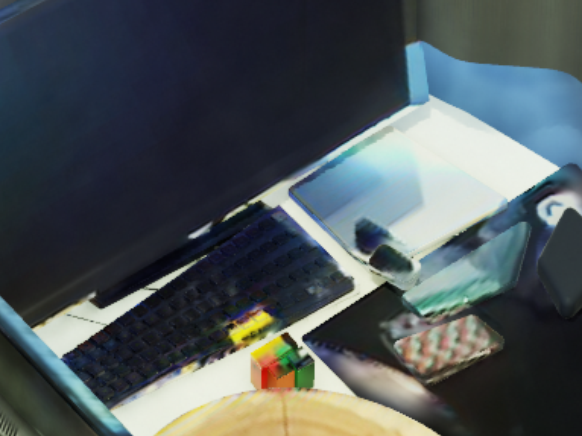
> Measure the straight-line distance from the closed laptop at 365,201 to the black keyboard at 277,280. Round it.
Approximately 0.2 meters.
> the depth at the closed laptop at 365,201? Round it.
Approximately 3.2 meters.
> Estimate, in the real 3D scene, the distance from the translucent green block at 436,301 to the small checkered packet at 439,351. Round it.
Approximately 0.1 meters.
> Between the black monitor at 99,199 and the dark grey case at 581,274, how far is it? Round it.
Approximately 0.5 meters.
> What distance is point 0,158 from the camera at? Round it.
Approximately 2.9 meters.
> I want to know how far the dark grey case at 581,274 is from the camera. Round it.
Approximately 3.1 meters.
